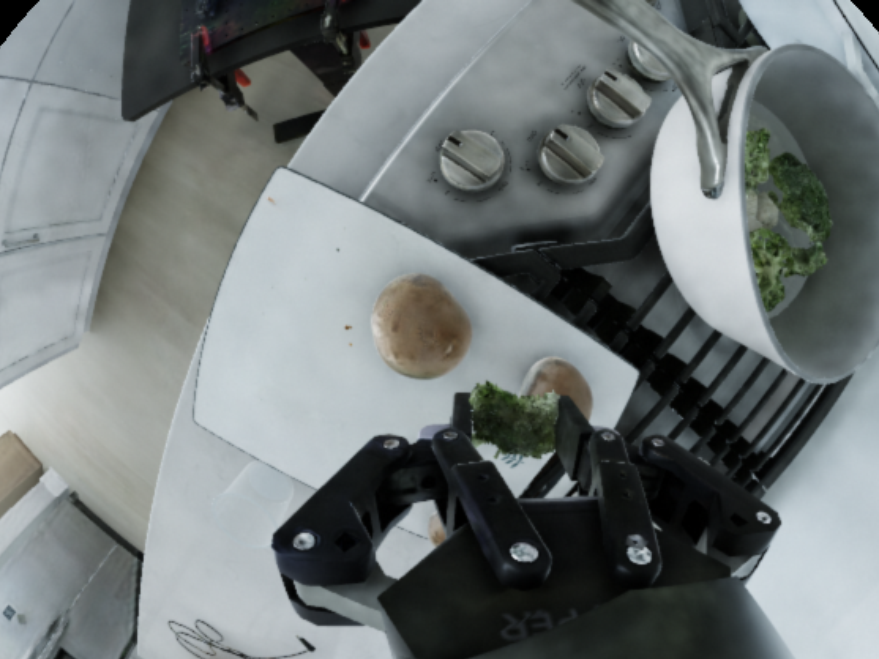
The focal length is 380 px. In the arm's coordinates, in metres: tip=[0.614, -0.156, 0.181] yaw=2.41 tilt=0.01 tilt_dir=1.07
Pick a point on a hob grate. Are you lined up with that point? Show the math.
Hob grate: pixel (627, 246)
Where the gripper would land: (490, 352)
Offset right in the image ≈ 0.092 m
Offset up in the image ≈ 0.077 m
Image right, in the arm's axes = (cos(yaw), sin(yaw)) = (cos(2.41), sin(2.41)) = (-0.744, 0.668)
Image up, in the arm's axes = (-sin(yaw), cos(yaw)) = (-0.668, -0.744)
Move = offset right · image right + offset up · image up = 0.092 · (-0.744, 0.668) + 0.077 · (-0.668, -0.744) = (-0.120, 0.004) m
New position = tip + move = (0.614, -0.156) + (-0.120, 0.004) = (0.494, -0.152) m
Length of the move = √((-0.120)² + 0.004²) = 0.120 m
Lined up (within 0.02 m)? 0.120 ≥ 0.02, so no
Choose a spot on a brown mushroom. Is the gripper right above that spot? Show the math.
Brown mushroom: pixel (406, 308)
Where the gripper would land: (490, 352)
Offset right in the image ≈ -0.051 m
Offset up in the image ≈ 0.037 m
Image right, in the arm's axes = (cos(yaw), sin(yaw)) = (cos(2.41), sin(2.41)) = (-0.744, 0.668)
Image up, in the arm's axes = (-sin(yaw), cos(yaw)) = (-0.668, -0.744)
Move = offset right · image right + offset up · image up = -0.051 · (-0.744, 0.668) + 0.037 · (-0.668, -0.744) = (0.013, -0.062) m
New position = tip + move = (0.614, -0.156) + (0.013, -0.062) = (0.627, -0.218) m
Length of the move = √(0.013² + (-0.062)²) = 0.063 m
Lined up (within 0.02 m)? 0.063 ≥ 0.02, so no
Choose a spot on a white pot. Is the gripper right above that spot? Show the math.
White pot: pixel (827, 323)
Where the gripper would land: (490, 352)
Offset right in the image ≈ 0.256 m
Offset up in the image ≈ 0.054 m
Image right, in the arm's axes = (cos(yaw), sin(yaw)) = (cos(2.41), sin(2.41)) = (-0.744, 0.668)
Image up, in the arm's axes = (-sin(yaw), cos(yaw)) = (-0.668, -0.744)
Move = offset right · image right + offset up · image up = 0.256 · (-0.744, 0.668) + 0.054 · (-0.668, -0.744) = (-0.227, 0.131) m
New position = tip + move = (0.614, -0.156) + (-0.227, 0.131) = (0.387, -0.025) m
Length of the move = √((-0.227)² + 0.131²) = 0.262 m
Lined up (within 0.02 m)? 0.262 ≥ 0.02, so no
